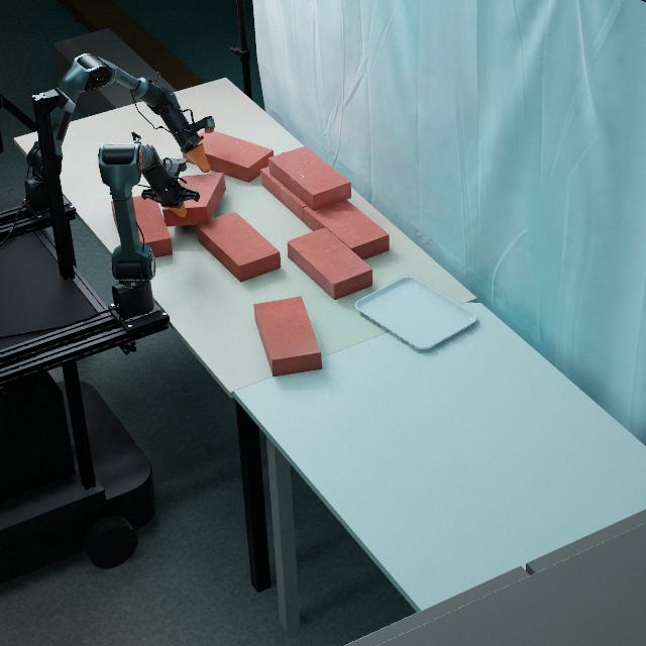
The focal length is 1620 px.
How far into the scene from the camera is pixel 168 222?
14.001 ft

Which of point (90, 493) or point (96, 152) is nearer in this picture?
point (90, 493)

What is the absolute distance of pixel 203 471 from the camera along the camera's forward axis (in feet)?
15.327

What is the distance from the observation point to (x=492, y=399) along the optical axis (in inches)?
145.80

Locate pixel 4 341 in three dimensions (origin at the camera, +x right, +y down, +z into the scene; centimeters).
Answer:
(-78.3, 4.6, 397.5)

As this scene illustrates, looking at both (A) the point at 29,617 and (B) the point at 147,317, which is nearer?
(B) the point at 147,317

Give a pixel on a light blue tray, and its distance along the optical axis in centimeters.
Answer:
[401, 300], 402.8 centimeters

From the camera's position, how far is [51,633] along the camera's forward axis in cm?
418.4

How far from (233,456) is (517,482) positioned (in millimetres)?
1422

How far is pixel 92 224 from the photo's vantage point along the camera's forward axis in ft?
14.332

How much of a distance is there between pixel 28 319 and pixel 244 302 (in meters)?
0.542

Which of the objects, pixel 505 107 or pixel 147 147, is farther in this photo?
pixel 147 147

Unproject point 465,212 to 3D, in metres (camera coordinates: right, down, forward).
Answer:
(0.354, -0.274, 4.007)

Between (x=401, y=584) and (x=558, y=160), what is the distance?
3.316 ft

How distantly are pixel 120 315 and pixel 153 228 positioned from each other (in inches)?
15.05

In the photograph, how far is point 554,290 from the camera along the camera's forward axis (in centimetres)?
376.2

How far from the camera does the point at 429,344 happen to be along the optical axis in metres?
3.873

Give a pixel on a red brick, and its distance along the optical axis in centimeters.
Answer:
(314, 259), 410.5 centimeters

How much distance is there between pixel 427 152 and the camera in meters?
4.091
